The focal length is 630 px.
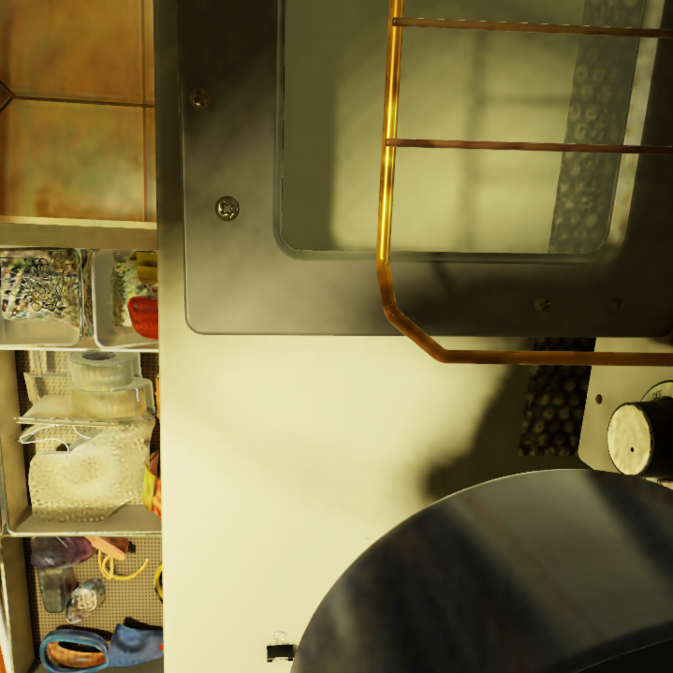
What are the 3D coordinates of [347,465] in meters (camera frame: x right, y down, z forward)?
(0.006, 0.069, 0.332)

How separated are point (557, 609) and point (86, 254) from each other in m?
0.436

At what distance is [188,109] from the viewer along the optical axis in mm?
220

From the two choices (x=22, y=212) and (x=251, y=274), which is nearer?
(x=251, y=274)

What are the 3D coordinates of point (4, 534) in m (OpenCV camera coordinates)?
(-0.263, 0.156, 0.470)

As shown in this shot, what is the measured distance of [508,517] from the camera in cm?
9.8

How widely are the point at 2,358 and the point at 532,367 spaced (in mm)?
373

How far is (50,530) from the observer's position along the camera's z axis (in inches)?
18.69

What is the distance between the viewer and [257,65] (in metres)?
0.221

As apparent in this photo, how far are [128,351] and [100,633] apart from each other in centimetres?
28.2

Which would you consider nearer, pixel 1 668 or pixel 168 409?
pixel 168 409

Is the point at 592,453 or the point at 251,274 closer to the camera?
the point at 251,274

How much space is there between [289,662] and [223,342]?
0.193 meters

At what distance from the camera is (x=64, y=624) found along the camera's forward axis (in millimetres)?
534

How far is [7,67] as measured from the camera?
3.576ft

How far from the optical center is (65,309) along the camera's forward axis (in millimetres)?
454

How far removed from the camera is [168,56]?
281 millimetres
